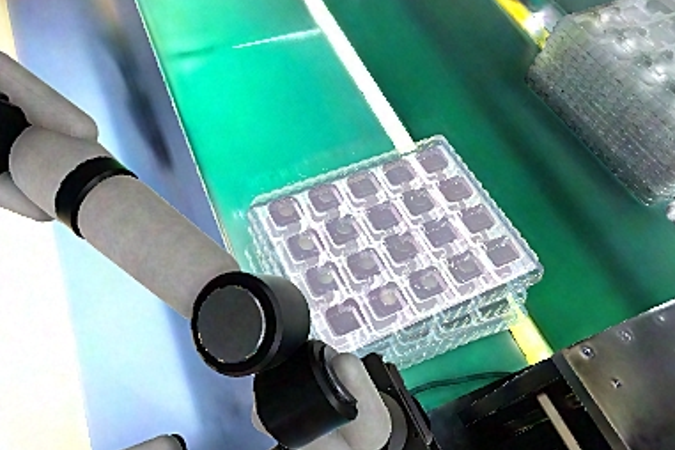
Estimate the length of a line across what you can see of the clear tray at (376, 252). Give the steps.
Real size ≈ 24.6 cm
Edge pixels: (360, 168), (433, 329)
Size in the image = √((433 − 360)² + (329 − 168)²) = 177 px
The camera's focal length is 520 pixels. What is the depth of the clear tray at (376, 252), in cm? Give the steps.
Depth = focal length × real size ÷ size in the image = 520 × 24.6 ÷ 177 = 72.3 cm
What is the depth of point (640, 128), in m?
0.816
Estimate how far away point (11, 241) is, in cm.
157.1
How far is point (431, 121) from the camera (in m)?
0.937
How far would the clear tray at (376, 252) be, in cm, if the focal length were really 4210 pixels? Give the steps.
Depth = focal length × real size ÷ size in the image = 4210 × 24.6 ÷ 177 = 585.1 cm
